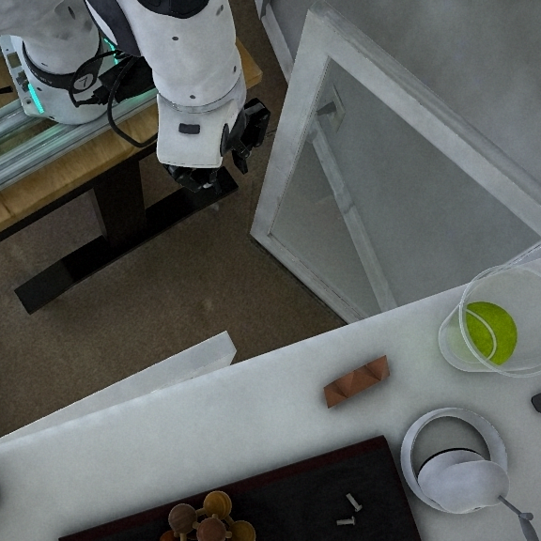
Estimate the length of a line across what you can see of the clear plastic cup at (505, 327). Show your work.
True size ≈ 9.3 cm
Edges: (500, 373), (513, 264)
Apparent size = √((513 − 500)² + (373 − 264)²) = 110 px
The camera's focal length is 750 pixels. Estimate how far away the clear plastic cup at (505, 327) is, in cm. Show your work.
Distance from the camera = focal length × true size ÷ apparent size = 750 × 9.3 ÷ 110 = 63.4 cm
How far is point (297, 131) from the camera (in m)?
1.256
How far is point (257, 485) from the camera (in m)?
0.662
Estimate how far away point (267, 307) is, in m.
1.950
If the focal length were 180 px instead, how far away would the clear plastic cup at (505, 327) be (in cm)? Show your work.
Distance from the camera = focal length × true size ÷ apparent size = 180 × 9.3 ÷ 110 = 15.2 cm
